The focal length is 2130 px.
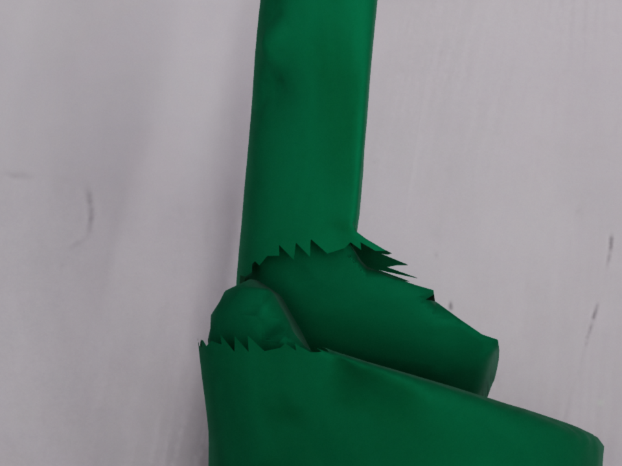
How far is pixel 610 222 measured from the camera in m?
0.70

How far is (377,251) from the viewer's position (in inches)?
20.51

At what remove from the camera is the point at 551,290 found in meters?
0.69

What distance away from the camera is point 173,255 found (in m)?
0.69

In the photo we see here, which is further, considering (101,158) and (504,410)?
(101,158)

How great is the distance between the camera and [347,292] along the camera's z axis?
0.52 meters

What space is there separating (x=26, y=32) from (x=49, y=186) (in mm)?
59

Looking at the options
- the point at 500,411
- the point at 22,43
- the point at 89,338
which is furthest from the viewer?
the point at 22,43

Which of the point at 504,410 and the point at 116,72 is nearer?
the point at 504,410

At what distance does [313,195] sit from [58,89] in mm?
213

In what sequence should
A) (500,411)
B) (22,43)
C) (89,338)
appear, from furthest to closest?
(22,43) > (89,338) > (500,411)

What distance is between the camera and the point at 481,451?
0.51 m

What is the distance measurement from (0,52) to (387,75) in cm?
13.0

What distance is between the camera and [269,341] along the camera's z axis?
50.9cm

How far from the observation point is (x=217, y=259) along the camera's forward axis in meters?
0.69

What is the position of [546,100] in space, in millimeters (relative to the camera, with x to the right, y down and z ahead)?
(79, -44, 715)

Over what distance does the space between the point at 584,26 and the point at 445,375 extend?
226 millimetres

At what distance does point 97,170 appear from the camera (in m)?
0.70

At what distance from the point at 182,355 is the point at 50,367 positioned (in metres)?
0.04

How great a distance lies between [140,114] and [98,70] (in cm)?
2.2

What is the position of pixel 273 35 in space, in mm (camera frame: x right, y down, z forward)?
(-9, -49, 527)

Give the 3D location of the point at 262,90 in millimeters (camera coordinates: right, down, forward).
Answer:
(-12, -36, 535)

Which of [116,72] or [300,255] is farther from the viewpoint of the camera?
[116,72]
